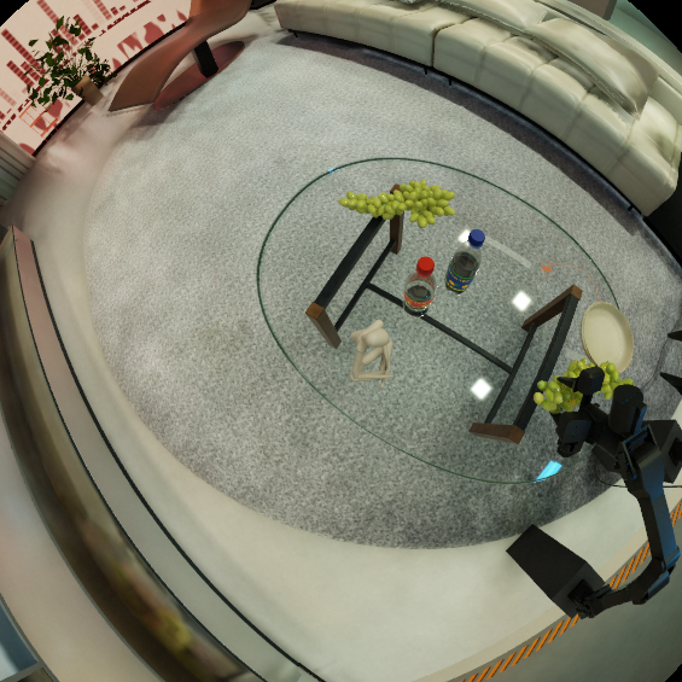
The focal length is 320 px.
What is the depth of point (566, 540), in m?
0.865
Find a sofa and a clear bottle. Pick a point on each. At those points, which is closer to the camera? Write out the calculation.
Sofa: at (560, 97), depth ≈ 83.7 cm
Clear bottle: at (419, 293), depth ≈ 57.3 cm
Compare the depths: 57.3 < 83.7
Answer: clear bottle
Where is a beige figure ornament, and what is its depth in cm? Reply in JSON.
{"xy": [379, 339], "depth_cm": 52.0}
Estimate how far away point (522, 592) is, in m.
0.857
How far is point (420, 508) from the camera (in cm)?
99.0
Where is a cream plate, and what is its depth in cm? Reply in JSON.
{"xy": [611, 333], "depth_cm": 62.4}
